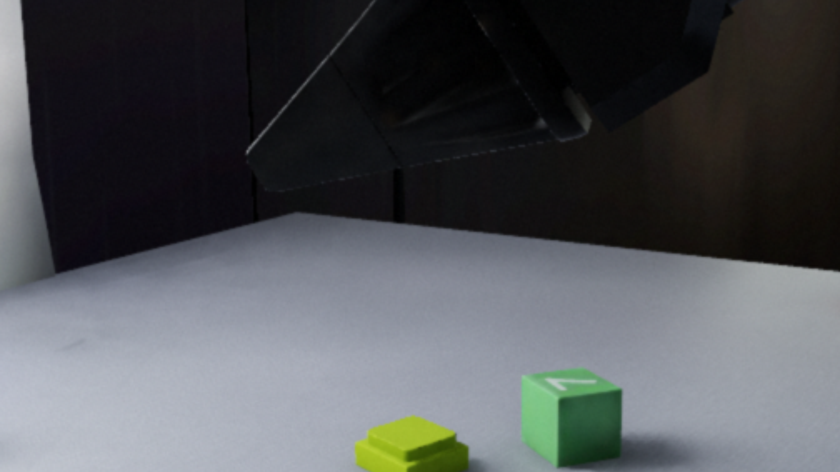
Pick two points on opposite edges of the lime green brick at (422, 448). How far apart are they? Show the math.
True size: about 3.8 cm
Opposite edges: (363, 468), (456, 437)
Size in the image = sqrt((456 - 363)^2 + (468 - 437)^2) = 98 px
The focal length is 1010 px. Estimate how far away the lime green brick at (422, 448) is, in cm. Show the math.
Distance = focal length * true size / size in the image = 1010 * 3.8 / 98 = 39.2 cm
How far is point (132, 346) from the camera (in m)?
0.562
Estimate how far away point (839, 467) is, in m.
0.388
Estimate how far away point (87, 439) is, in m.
0.431
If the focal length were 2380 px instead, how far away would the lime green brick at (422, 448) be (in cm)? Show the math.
Distance = focal length * true size / size in the image = 2380 * 3.8 / 98 = 92.3 cm
